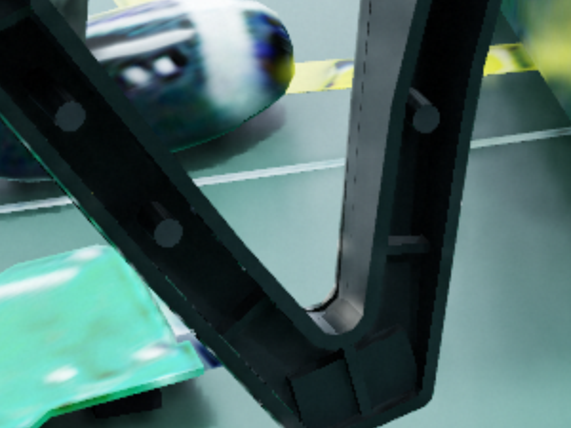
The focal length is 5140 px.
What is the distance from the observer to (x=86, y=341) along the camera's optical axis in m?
0.943

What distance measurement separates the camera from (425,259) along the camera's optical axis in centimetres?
46.9

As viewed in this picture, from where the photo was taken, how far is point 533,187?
1044mm

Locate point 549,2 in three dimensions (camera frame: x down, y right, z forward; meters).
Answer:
(-0.045, 0.056, 1.090)

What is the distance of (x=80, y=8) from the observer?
56.0 cm

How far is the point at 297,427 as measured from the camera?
468 mm

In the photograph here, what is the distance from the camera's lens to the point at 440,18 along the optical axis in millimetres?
461

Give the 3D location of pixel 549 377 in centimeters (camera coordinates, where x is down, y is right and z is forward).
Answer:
(3.0, 4.8, 94.2)

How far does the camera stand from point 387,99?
0.456 m

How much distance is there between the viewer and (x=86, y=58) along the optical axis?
0.435m

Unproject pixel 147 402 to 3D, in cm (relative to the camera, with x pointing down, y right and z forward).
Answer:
(3.4, -2.5, 94.1)

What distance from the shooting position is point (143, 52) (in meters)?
1.068

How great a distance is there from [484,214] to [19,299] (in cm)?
11.0
